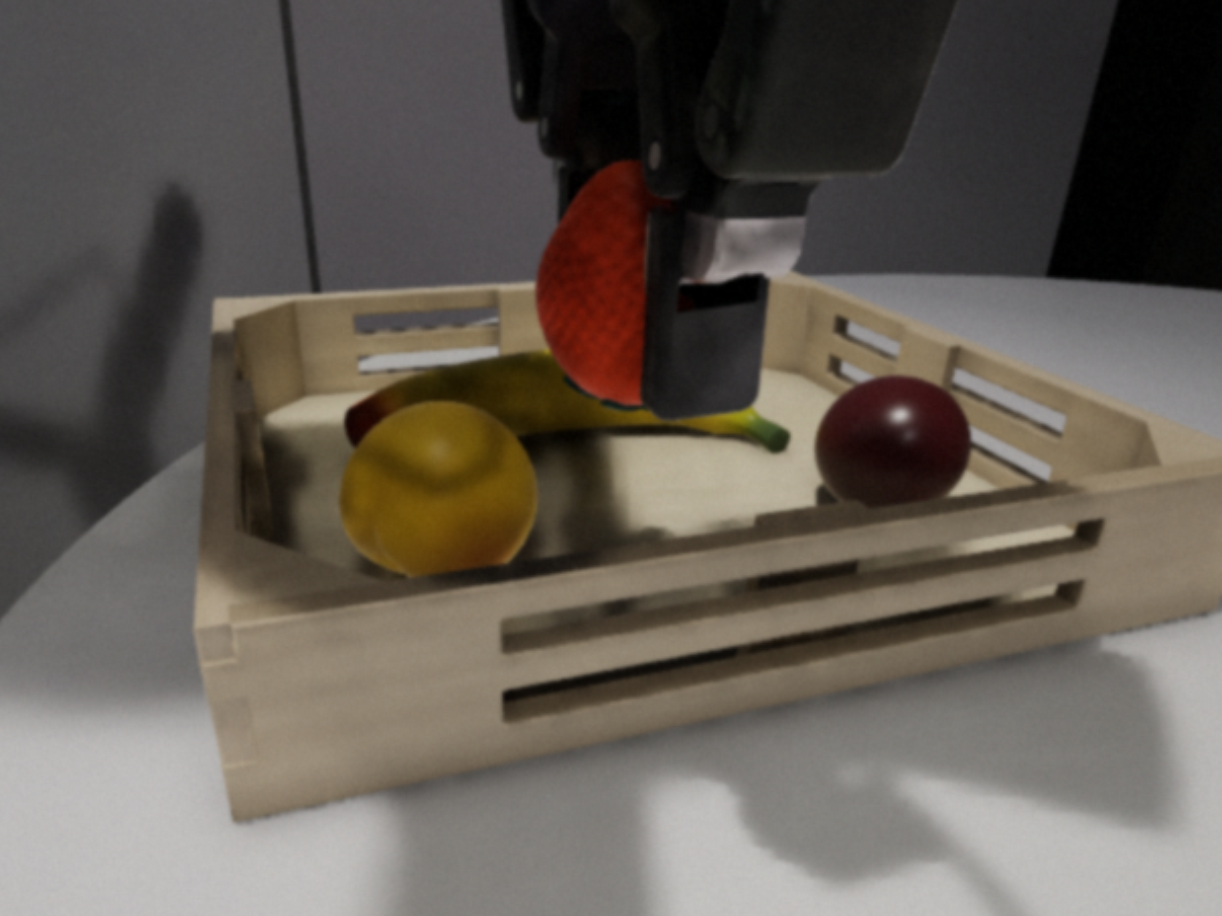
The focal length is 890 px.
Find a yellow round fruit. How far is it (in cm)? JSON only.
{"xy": [471, 513], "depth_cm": 25.4}
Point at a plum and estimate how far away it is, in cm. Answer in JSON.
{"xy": [890, 438], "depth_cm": 30.4}
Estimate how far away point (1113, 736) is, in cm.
23.5
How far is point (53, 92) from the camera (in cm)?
98.9
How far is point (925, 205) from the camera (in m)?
1.17
